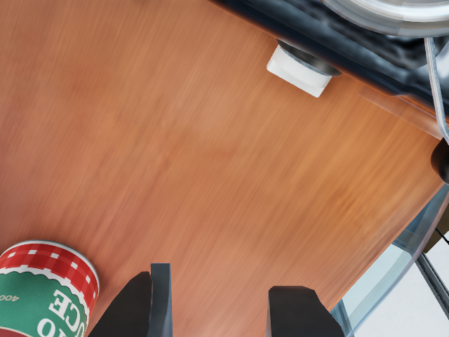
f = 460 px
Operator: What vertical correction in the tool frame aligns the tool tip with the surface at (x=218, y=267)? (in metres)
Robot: down: 0.088 m
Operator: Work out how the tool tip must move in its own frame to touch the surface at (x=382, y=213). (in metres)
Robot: right: 0.092 m; down: 0.049 m; forward: 0.120 m
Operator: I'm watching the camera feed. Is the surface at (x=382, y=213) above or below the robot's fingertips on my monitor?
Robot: above
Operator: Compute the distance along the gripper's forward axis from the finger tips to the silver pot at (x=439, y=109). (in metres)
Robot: 0.041 m
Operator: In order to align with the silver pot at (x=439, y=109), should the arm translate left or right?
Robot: right
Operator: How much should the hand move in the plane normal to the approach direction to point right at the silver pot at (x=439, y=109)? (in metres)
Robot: right: 0.073 m; up: 0.042 m
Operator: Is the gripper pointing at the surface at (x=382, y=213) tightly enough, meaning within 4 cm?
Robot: no
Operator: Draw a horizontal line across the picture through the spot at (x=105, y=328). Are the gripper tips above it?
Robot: yes
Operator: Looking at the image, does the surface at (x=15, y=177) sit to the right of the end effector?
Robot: no
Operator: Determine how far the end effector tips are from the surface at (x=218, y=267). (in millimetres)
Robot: 149 mm
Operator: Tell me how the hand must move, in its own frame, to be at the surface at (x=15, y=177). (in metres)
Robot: left: 0.113 m; down: 0.026 m; forward: 0.120 m
